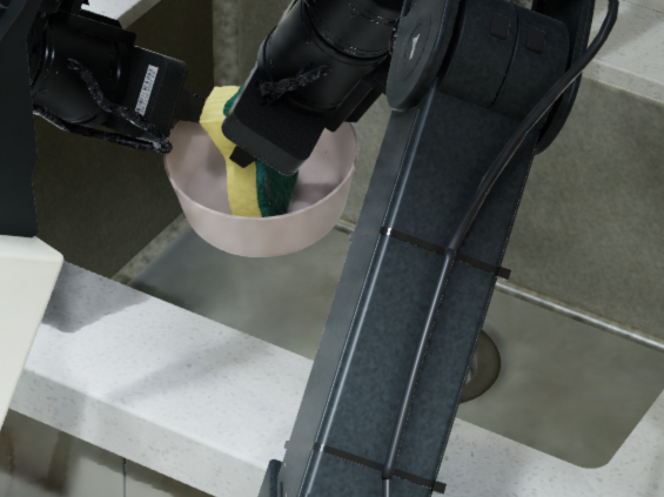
Along the camera's viewing axis, the spot at <268, 367> is 5.3 feet out.
Along the camera's viewing axis, the spot at <45, 376> is 5.2 feet out.
Along the camera's viewing axis, the spot at <237, 68> is 6.7 feet out.
Along the camera's viewing axis, the spot at <658, 371> is 6.4 feet out.
Along the camera's viewing axis, the spot at <456, 26> is 3.9 feet out.
Along the camera's viewing axis, the spot at <54, 82> is 5.0 feet out.
In this image, the depth of the spot at <86, 229> is roughly 6.4 feet.
